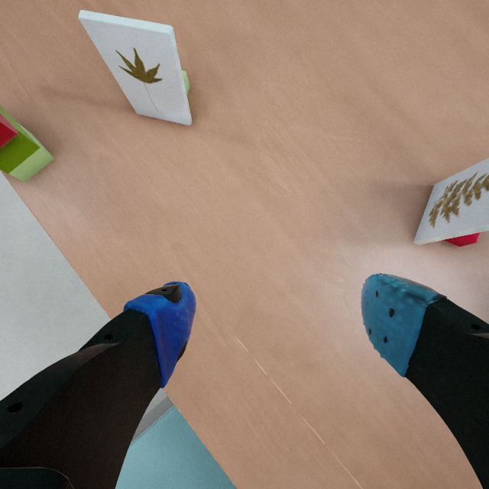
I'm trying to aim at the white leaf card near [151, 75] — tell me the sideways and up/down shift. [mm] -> Left: 76 mm and up: 62 mm.
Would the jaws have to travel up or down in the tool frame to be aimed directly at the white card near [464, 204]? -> Down.
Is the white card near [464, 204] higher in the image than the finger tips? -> Yes.
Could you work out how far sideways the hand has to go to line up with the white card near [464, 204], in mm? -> Right: 141 mm.
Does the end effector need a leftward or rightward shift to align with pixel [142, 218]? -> Left.
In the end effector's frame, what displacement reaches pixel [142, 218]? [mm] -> Left: 94 mm, down: 43 mm and forward: 154 mm.
